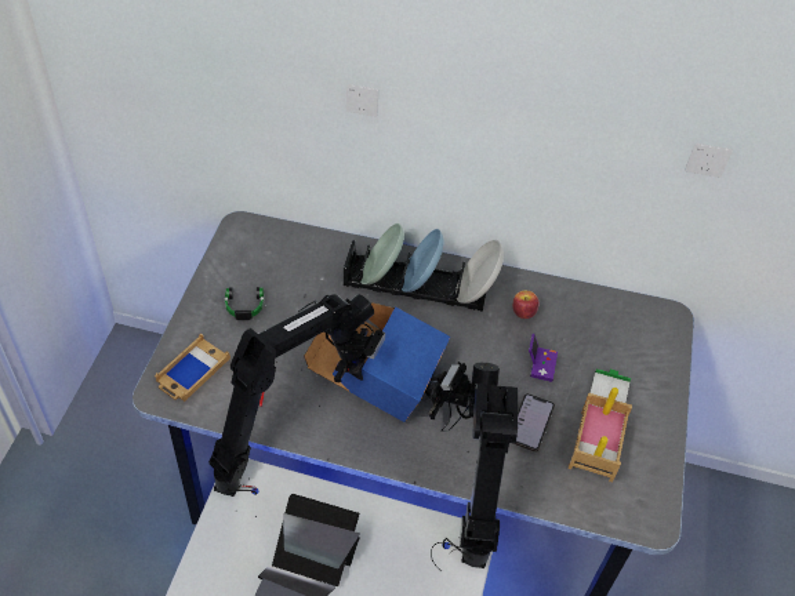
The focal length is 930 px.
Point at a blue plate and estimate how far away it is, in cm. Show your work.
Location: (427, 261)
Opposite edges: (405, 292), (441, 232)
Apparent size = √((441 − 405)² + (292 − 232)²) = 70 px
Physical size ≈ 19.4 cm
Distance = focal length × physical size ÷ apparent size = 930 × 19.4 ÷ 70 = 257.7 cm
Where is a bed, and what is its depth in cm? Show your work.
Location: (605, 393)
Opposite edges: (581, 418), (625, 428)
Apparent size = √((625 − 581)² + (428 − 418)²) = 45 px
Physical size ≈ 10.8 cm
Distance = focal length × physical size ÷ apparent size = 930 × 10.8 ÷ 45 = 223.2 cm
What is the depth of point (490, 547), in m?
2.060
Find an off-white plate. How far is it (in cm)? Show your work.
Location: (472, 286)
Opposite edges: (462, 303), (499, 241)
Apparent size = √((499 − 462)² + (303 − 241)²) = 72 px
Physical size ≈ 19.6 cm
Distance = focal length × physical size ÷ apparent size = 930 × 19.6 ÷ 72 = 253.2 cm
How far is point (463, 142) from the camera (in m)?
2.414
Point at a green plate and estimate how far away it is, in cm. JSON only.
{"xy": [391, 244], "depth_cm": 264.1}
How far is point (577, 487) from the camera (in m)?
2.227
